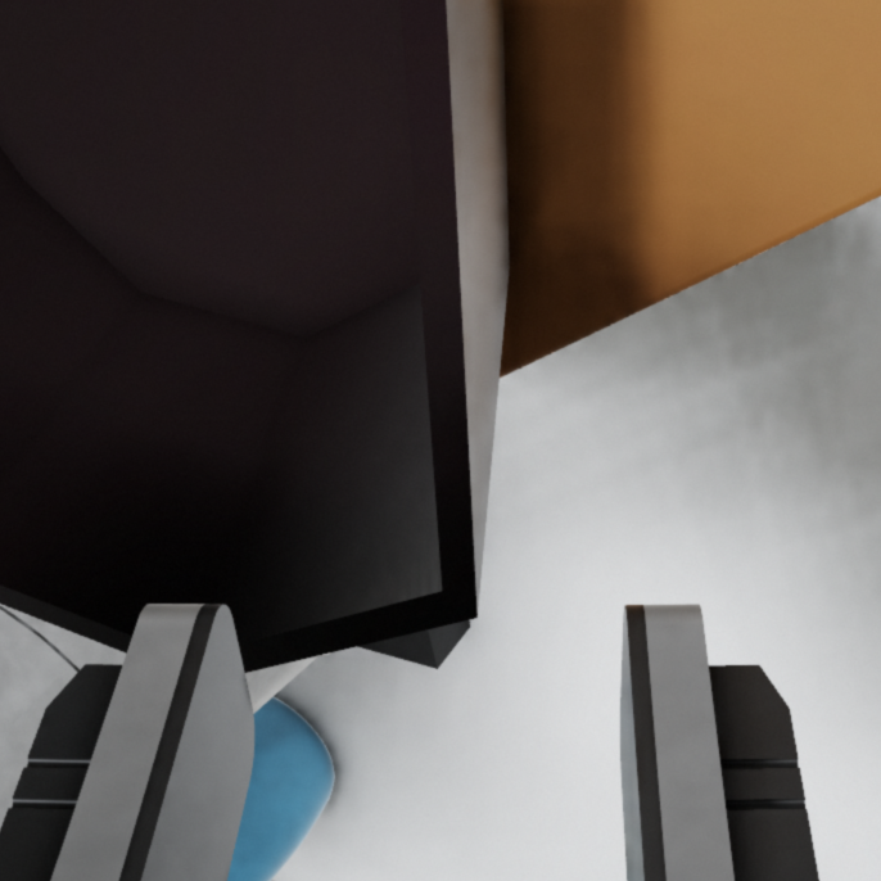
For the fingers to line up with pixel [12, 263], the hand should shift 4.1 in to the left.
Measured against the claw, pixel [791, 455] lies right.
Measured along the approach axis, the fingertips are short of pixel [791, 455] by 10.6 in.
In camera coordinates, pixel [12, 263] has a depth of 12.0 in.
